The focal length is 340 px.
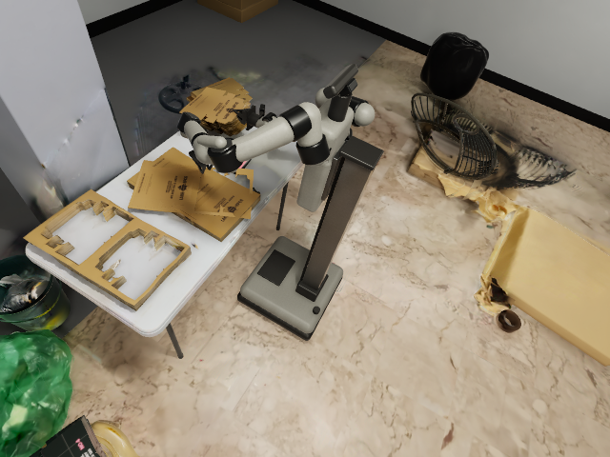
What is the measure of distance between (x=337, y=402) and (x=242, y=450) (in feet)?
1.74

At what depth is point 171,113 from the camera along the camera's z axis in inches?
116.44

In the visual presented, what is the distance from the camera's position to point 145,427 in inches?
64.25

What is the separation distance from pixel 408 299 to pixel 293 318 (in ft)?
2.80

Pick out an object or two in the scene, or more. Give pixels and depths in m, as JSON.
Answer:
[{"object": "brown cardboard sheet", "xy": [163, 187], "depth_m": 1.497}, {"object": "brown box blanks", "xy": [210, 100], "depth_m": 1.625}, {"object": "yellow wrapped block", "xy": [479, 295], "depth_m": 2.339}, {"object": "black wire basket", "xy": [469, 133], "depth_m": 2.439}, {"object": "printed cardboard sheet", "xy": [223, 192], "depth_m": 1.534}]

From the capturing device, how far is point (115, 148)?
1.46 metres

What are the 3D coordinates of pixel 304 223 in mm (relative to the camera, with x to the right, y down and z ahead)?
(-3, -38, 2509)

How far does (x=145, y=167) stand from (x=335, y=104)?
3.061 ft

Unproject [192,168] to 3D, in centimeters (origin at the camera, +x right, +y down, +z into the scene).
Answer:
(-52.2, -28.0, 159.1)

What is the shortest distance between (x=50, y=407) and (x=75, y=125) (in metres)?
1.28

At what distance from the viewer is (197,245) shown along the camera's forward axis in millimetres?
1397

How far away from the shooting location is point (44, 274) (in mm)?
1774

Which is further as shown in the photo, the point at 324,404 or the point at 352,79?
the point at 324,404

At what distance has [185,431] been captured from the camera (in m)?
1.65

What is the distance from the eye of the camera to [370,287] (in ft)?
7.50

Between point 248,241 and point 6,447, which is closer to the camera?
point 6,447

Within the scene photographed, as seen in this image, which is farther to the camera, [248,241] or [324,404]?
[248,241]

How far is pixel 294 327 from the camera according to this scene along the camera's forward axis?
1.90 metres
